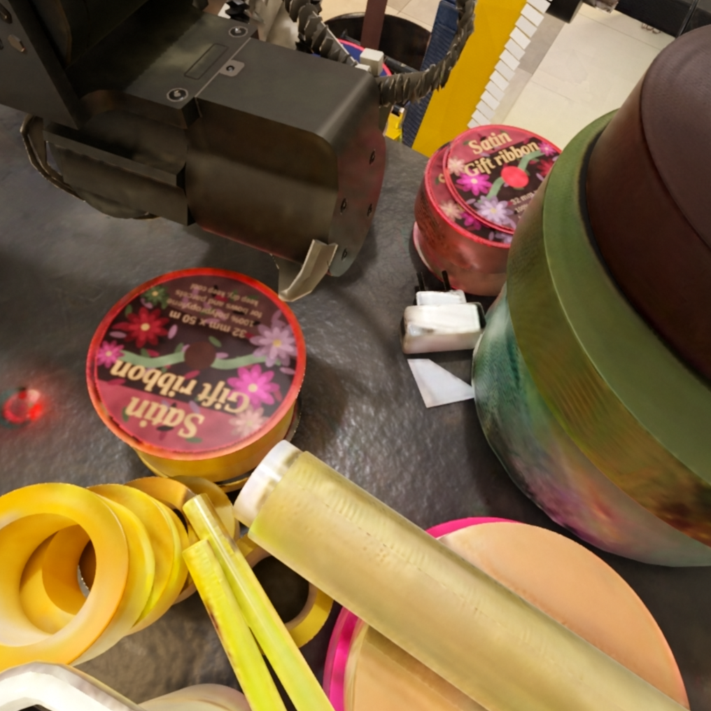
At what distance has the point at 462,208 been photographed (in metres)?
0.317

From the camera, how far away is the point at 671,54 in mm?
203

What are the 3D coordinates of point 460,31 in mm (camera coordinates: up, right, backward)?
(105, 34, -163)

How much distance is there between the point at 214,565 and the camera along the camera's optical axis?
189 millimetres

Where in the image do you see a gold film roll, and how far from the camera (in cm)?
(450,622), 17.2 cm

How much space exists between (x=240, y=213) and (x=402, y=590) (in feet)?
0.475

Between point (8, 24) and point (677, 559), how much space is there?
347mm

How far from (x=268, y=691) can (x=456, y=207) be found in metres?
0.270

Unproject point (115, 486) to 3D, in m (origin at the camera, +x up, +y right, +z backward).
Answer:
(-0.049, -0.089, -0.188)

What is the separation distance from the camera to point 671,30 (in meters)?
0.659

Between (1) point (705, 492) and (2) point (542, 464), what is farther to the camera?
(2) point (542, 464)

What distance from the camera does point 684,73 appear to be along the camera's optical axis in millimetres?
198

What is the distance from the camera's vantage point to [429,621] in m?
0.172

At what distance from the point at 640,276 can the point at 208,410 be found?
0.183 meters

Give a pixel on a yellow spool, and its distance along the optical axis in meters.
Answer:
[187, 371], 0.230 meters

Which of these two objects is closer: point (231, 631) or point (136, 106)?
point (136, 106)

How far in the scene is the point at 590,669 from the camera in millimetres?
173

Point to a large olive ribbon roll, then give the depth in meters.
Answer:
(563,283), 0.194 meters

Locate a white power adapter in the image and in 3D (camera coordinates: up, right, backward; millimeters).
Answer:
[427,317], at (24, 45, -317)

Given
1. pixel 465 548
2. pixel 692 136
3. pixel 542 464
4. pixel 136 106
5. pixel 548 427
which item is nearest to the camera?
pixel 136 106

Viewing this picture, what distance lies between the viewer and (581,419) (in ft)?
0.644
